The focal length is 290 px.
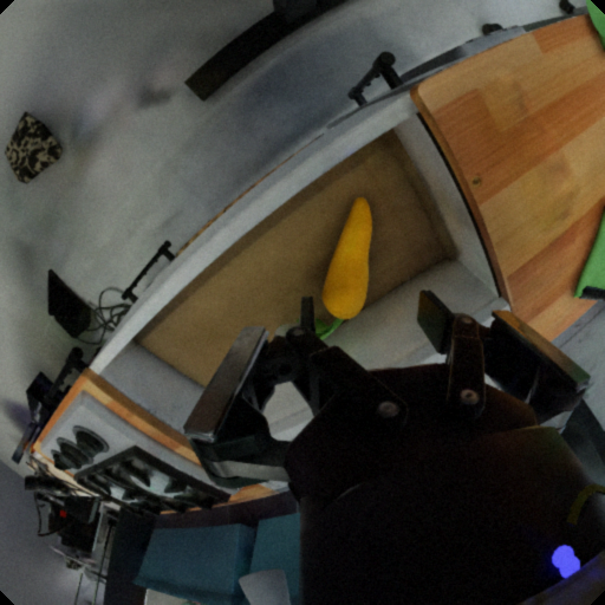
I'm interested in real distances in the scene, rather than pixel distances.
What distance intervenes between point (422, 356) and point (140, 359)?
10.93 inches

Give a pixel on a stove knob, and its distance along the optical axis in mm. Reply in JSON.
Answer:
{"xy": [76, 460], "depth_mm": 249}

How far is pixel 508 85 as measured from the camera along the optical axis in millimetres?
100

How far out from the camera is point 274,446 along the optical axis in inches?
3.09

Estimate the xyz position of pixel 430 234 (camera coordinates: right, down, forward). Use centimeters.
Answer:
(11.9, -6.3, 24.4)

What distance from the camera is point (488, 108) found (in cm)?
10.9

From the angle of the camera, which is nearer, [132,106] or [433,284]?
[433,284]

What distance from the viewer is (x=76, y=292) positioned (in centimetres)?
78.9

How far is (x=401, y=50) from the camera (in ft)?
1.56

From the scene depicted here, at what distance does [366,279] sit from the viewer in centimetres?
24.1

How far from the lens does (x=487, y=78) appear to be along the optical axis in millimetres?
100

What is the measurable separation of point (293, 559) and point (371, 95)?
2.746 feet

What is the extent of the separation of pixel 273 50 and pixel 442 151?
62.3 centimetres

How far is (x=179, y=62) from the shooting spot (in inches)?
18.75

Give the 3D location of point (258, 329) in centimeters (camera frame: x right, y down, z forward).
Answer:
(-1.9, 1.1, 12.0)

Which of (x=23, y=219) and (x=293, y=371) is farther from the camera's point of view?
(x=23, y=219)

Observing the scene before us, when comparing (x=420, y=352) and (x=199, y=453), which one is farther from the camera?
(x=420, y=352)

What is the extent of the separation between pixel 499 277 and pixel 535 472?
0.18 m
